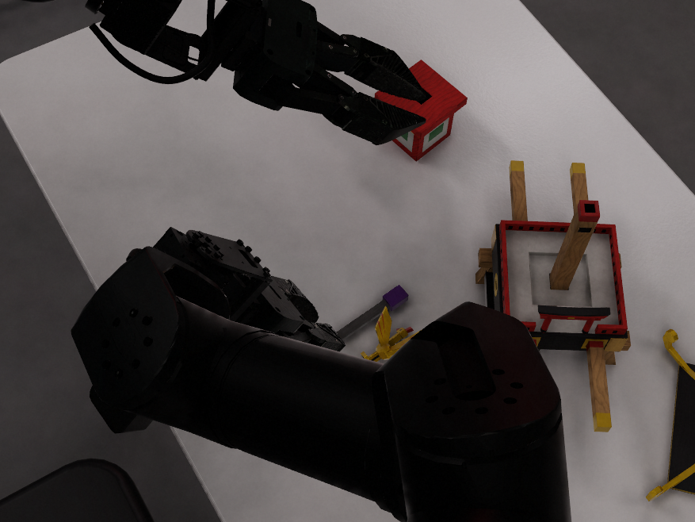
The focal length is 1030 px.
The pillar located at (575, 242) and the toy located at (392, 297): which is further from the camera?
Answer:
toy
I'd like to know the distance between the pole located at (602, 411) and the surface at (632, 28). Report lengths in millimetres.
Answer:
1583
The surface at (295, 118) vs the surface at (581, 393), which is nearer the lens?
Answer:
surface at (581, 393)
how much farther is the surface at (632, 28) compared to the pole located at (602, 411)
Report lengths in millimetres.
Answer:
1379
